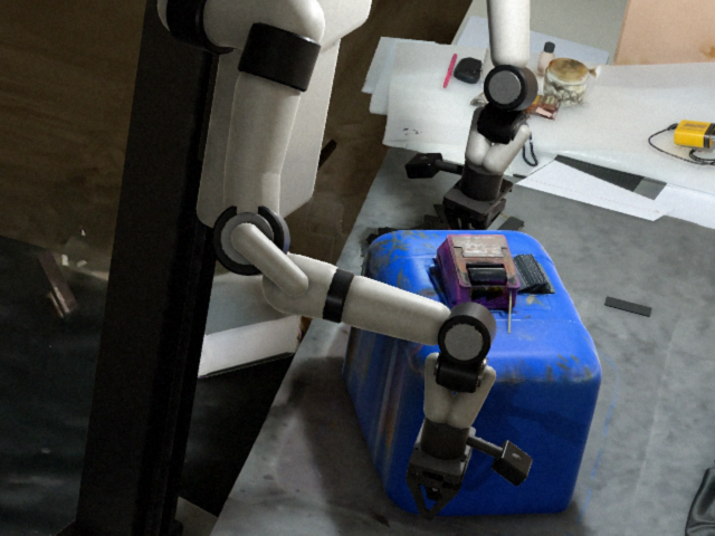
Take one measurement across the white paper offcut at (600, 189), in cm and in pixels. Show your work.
True span ≈ 22.0 cm
Edge pixels: (535, 172), (673, 209)
Span in pixels = √((673 - 535)² + (209 - 172)²) = 143 px
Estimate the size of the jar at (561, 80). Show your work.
True span ≈ 6.9 cm
Edge pixels: (544, 75), (586, 88)
Span in pixels = √((586 - 544)² + (88 - 75)²) = 44 px
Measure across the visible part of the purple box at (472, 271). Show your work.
True span ≈ 9.7 cm
Edge pixels: (441, 271), (515, 271)
Span in pixels = 515 - 441 = 74 px
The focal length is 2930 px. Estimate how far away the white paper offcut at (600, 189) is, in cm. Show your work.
Depth = focal length · true span / span in pixels = 2930 · 22.0 / 143 = 450.8 cm
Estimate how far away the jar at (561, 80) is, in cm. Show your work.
Depth = focal length · true span / span in pixels = 2930 · 6.9 / 44 = 459.5 cm
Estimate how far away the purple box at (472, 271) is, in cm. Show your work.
Depth = focal length · true span / span in pixels = 2930 · 9.7 / 74 = 384.1 cm
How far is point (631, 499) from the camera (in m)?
3.86
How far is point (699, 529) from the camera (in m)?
3.81
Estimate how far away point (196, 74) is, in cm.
379.6
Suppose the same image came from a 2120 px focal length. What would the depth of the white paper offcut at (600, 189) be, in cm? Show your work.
Depth = focal length · true span / span in pixels = 2120 · 22.0 / 143 = 326.2 cm
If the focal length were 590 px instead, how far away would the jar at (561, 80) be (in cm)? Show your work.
Depth = focal length · true span / span in pixels = 590 · 6.9 / 44 = 92.5 cm
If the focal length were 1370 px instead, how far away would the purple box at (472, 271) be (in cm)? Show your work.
Depth = focal length · true span / span in pixels = 1370 · 9.7 / 74 = 179.6 cm
